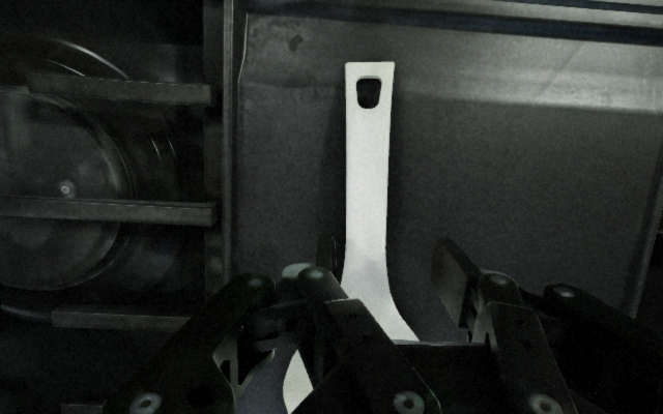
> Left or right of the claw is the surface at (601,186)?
Confirmed: right.
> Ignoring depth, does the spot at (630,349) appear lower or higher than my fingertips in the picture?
The spot at (630,349) is lower in the picture.
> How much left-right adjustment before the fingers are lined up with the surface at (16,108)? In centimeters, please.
Around 19.3 cm to the left.
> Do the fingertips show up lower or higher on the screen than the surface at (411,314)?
The fingertips are higher in the image.
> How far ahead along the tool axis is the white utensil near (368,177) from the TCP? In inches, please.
Around 0.6 in to go.
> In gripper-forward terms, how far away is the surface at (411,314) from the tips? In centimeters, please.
About 2.6 cm.
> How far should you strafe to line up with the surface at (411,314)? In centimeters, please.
It comes to 2.4 cm to the right.
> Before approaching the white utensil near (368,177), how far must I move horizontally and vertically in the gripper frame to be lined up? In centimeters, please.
Go 0.5 cm to the left and 3.1 cm up.
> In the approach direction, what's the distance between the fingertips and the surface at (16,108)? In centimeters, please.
About 6.6 cm along the axis.
